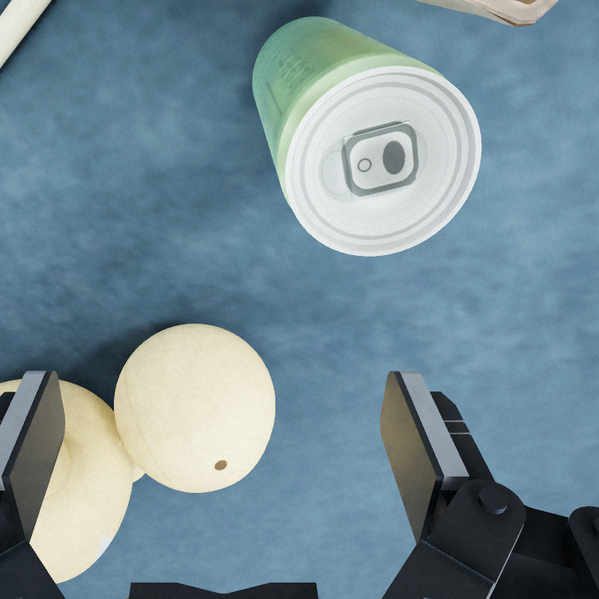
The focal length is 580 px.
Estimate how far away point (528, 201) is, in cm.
31.9
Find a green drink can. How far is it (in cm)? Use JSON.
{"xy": [349, 124], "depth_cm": 15.5}
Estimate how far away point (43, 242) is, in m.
0.33
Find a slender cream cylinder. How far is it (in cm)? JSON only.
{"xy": [19, 24], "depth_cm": 25.9}
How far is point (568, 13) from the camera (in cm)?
27.1
